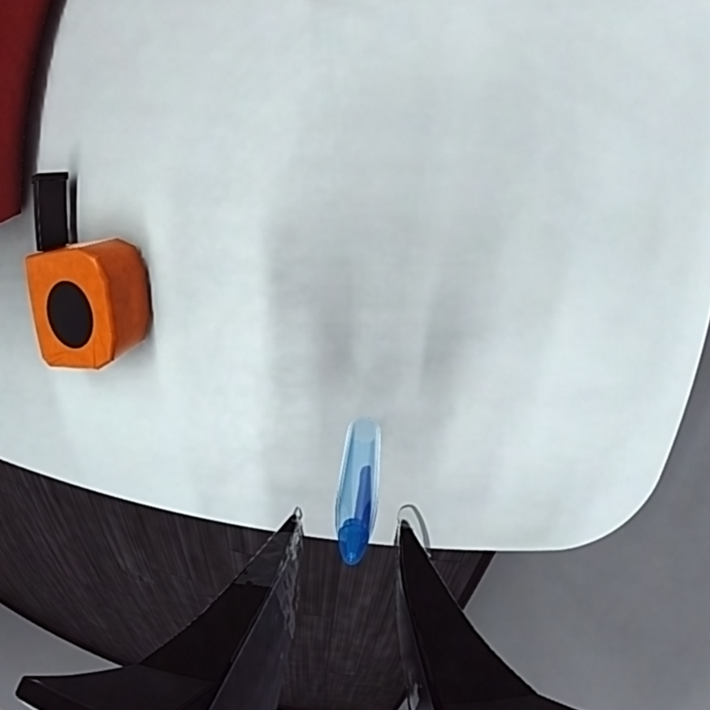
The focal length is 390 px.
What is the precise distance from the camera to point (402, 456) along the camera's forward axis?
0.159 meters

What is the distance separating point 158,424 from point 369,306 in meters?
0.111

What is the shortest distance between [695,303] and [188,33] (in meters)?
0.227

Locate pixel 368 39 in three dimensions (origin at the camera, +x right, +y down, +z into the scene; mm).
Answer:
(2, -106, 102)

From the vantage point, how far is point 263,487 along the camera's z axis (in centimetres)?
17.2

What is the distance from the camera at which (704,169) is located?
0.328ft

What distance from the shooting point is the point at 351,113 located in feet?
0.370

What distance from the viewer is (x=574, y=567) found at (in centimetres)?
59.4

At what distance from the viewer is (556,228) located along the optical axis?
0.393ft

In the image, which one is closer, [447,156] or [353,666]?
[447,156]

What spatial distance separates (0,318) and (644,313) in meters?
0.308

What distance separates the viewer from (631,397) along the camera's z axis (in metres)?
0.140

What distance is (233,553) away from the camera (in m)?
1.154

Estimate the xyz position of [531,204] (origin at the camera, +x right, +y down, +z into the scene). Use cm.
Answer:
(5.9, -5.3, 11.8)

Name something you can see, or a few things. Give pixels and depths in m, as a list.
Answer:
- tape measure (86, 277): 0.112 m

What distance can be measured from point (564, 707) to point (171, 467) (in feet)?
0.604

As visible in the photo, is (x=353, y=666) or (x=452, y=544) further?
(x=353, y=666)

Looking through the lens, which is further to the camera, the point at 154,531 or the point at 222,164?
the point at 154,531
